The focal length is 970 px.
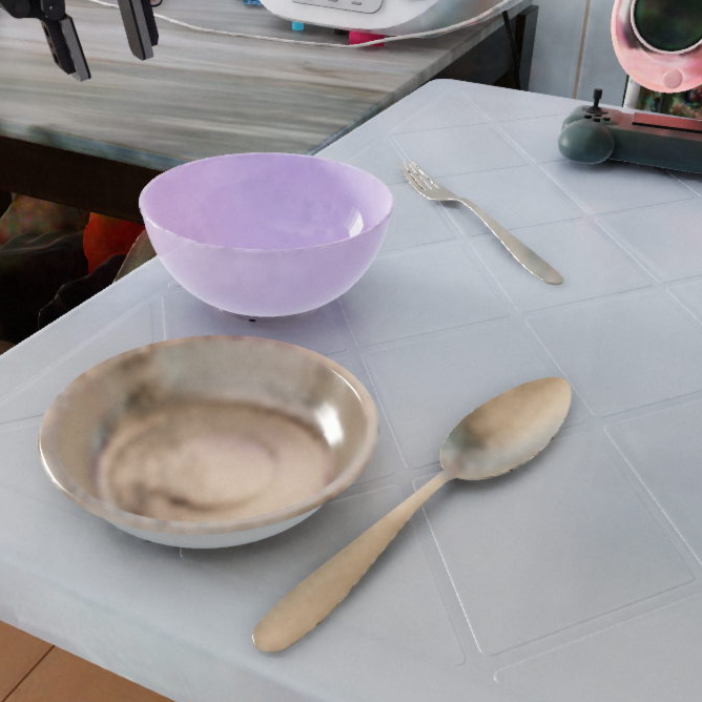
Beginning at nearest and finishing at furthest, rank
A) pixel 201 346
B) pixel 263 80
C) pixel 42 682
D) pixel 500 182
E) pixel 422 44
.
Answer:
pixel 201 346, pixel 500 182, pixel 263 80, pixel 422 44, pixel 42 682

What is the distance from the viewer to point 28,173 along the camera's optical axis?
953 millimetres

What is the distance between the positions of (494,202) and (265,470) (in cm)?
37.5

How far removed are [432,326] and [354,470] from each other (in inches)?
7.39

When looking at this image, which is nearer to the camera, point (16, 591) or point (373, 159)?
point (16, 591)

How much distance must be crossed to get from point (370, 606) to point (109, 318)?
270 millimetres

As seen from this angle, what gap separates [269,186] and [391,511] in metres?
0.294

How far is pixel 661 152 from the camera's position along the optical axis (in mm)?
806

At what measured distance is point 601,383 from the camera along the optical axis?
53.7 centimetres

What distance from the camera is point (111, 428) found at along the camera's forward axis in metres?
0.477

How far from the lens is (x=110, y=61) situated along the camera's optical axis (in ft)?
3.443

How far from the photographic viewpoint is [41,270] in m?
1.807

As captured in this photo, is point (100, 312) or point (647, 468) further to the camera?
point (100, 312)

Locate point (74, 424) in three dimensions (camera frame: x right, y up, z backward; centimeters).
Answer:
(-12.9, -3.4, -45.5)

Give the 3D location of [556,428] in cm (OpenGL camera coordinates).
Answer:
(10.4, -3.9, -49.0)

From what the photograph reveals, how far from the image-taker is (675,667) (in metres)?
0.371

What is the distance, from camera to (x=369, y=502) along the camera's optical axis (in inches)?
17.53
